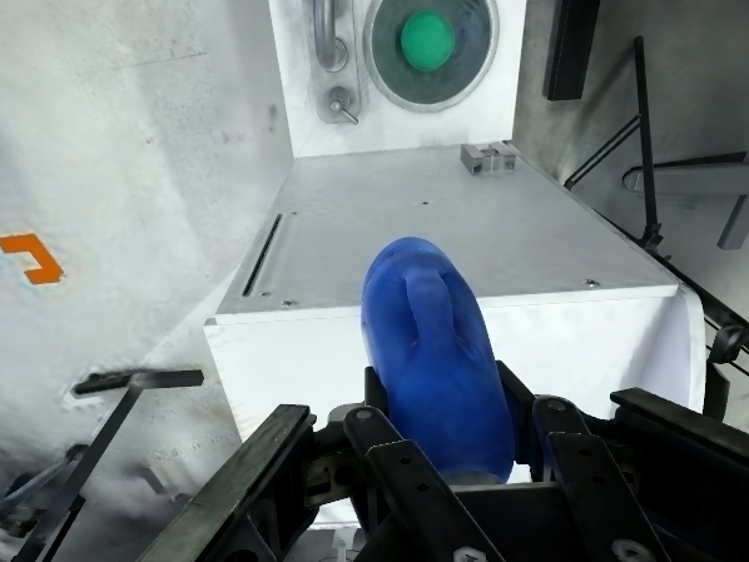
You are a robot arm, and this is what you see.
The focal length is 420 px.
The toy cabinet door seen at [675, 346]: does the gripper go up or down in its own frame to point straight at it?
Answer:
Down
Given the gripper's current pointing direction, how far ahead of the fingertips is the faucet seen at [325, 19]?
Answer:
25.5 centimetres
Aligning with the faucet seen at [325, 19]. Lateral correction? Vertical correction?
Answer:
Left: 5.7 centimetres; up: 22.5 centimetres
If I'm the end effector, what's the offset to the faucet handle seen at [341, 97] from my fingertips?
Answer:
Left: 4.8 centimetres; up: 19.2 centimetres; forward: 39.2 centimetres
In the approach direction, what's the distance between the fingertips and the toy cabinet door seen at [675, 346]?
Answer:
9.4 centimetres
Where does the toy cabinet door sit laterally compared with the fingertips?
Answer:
Right: 17.0 centimetres
